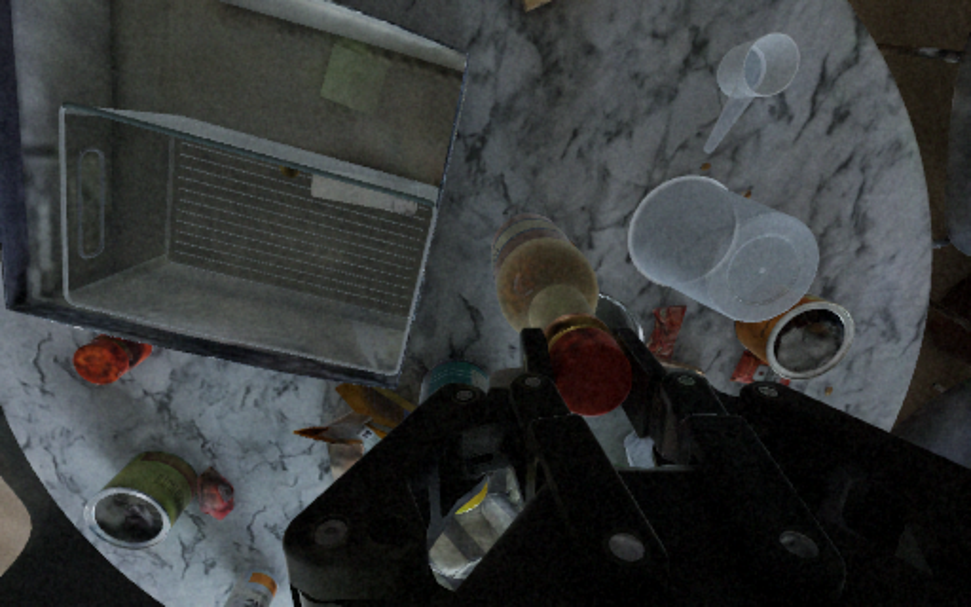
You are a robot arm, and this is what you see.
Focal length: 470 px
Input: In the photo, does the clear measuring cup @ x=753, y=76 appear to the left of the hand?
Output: no
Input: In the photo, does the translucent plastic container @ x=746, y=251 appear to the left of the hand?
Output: no
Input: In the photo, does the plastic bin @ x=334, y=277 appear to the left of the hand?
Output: yes
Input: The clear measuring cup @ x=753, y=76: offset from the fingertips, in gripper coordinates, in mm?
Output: 221 mm right, 123 mm up, 322 mm forward
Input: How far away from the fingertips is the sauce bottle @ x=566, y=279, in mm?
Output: 37 mm
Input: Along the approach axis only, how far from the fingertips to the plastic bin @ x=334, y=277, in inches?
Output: 12.2 in
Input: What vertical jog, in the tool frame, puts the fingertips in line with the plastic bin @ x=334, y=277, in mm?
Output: 66 mm down
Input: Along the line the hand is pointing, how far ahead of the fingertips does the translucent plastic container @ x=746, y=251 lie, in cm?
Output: 18.4 cm
